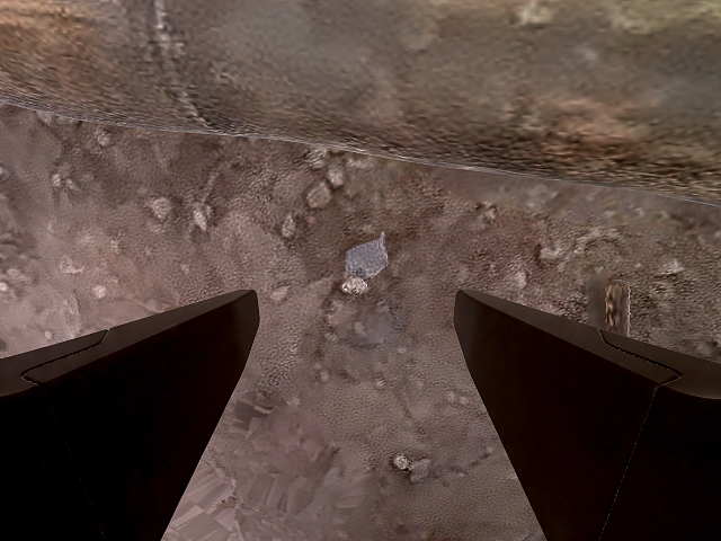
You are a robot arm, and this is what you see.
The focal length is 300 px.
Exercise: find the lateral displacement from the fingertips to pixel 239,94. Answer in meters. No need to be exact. 0.03 m left
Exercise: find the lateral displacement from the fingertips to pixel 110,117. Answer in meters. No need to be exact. 0.08 m left
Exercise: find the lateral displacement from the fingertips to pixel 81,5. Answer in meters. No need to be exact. 0.07 m left
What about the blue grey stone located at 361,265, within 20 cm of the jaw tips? Yes
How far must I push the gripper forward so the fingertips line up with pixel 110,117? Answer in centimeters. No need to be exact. 3 cm
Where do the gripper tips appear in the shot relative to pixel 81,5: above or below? Below
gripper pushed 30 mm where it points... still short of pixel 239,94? No
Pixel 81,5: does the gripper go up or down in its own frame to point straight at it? Up
